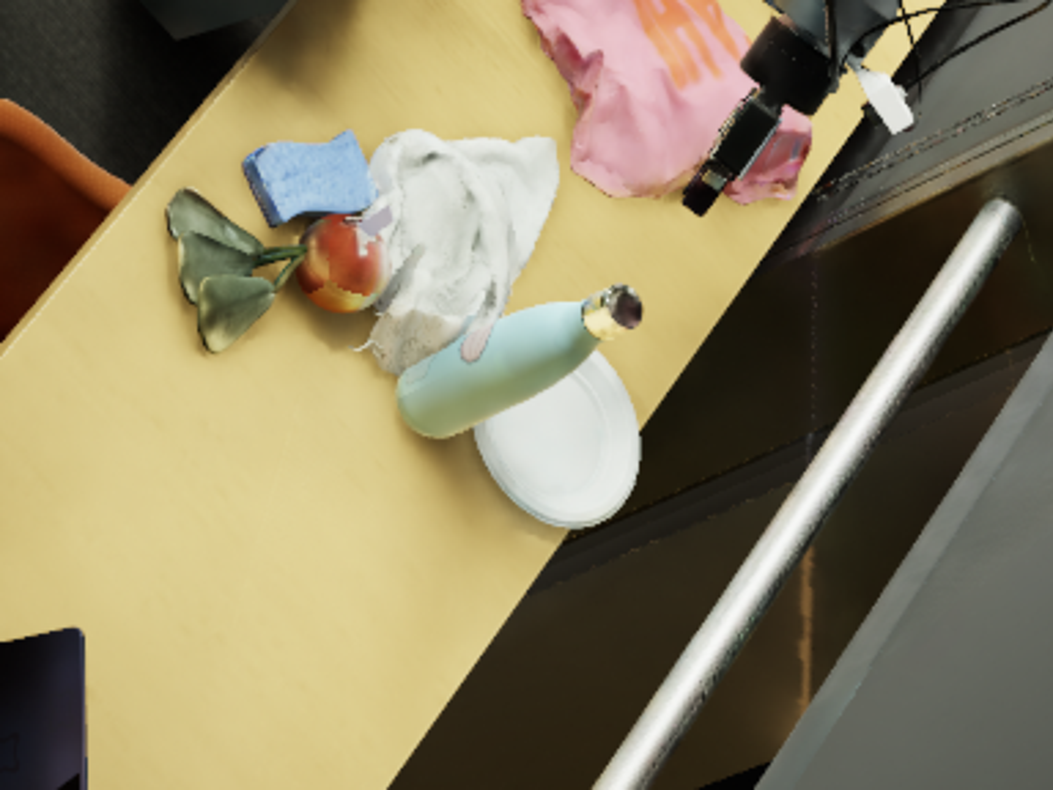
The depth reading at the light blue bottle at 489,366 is 4.3 m.
